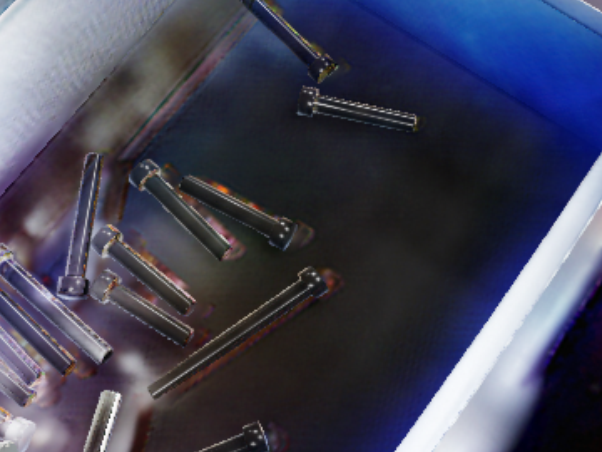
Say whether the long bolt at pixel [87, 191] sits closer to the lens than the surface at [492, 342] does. No
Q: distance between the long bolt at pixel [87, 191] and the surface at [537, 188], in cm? I get 16.6 centimetres.
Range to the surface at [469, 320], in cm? Somewhere near 37.9 centimetres.
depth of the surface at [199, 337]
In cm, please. Roughly 38.5 centimetres.
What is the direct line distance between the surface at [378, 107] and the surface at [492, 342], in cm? Around 12.5 centimetres.
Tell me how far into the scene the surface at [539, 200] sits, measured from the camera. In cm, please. The surface at [539, 200] sits about 39.3 centimetres away.
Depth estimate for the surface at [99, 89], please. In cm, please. 42.3 centimetres.
